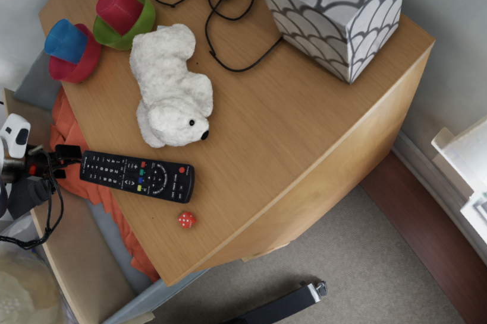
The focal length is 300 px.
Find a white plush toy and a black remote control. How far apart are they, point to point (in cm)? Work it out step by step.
White plush toy: pixel (165, 98), depth ~ 35.6 cm
Black remote control: pixel (162, 186), depth ~ 37.5 cm
Difference in the image plane ~ 11.0 cm
Depth difference = 37.5 - 35.6 = 1.9 cm
Distance = sqrt(difference in the image plane**2 + depth difference**2) = sqrt(11.0**2 + 1.9**2) = 11.2 cm
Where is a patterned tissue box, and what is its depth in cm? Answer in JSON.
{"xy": [349, 3], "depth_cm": 22.2}
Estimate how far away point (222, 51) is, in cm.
41.4
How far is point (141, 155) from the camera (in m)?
0.428
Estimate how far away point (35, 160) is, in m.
0.489
